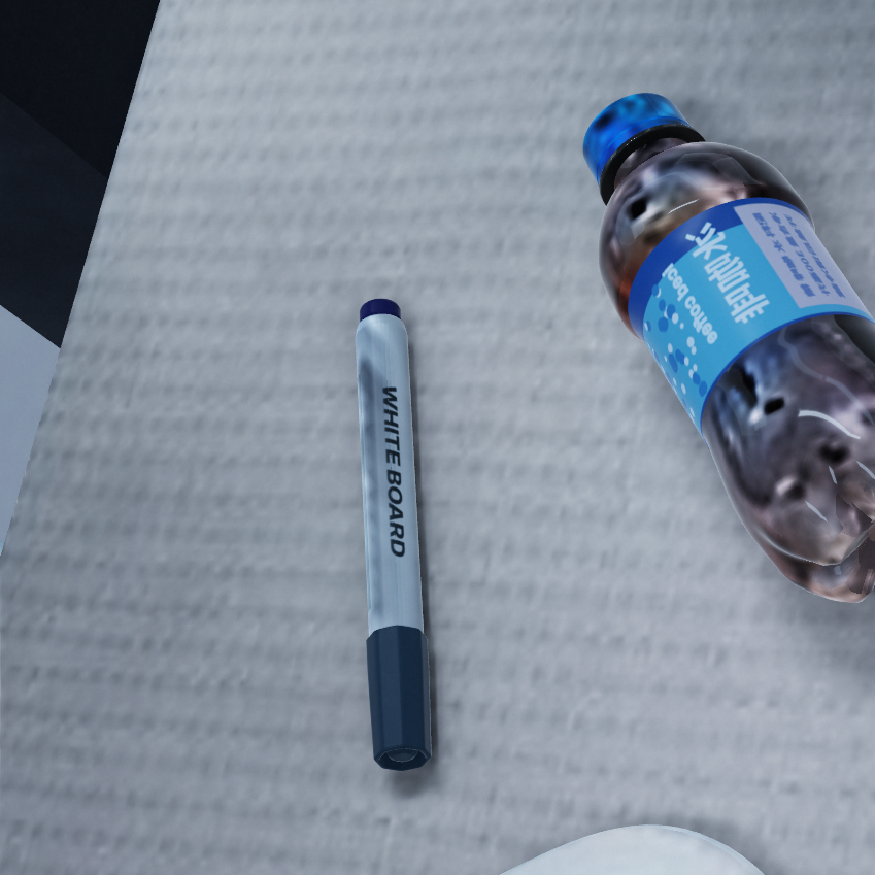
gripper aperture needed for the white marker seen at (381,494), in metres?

0.014 m.

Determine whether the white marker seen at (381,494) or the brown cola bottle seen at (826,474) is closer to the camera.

The brown cola bottle.

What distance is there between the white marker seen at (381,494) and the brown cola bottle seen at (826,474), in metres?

0.158 m.

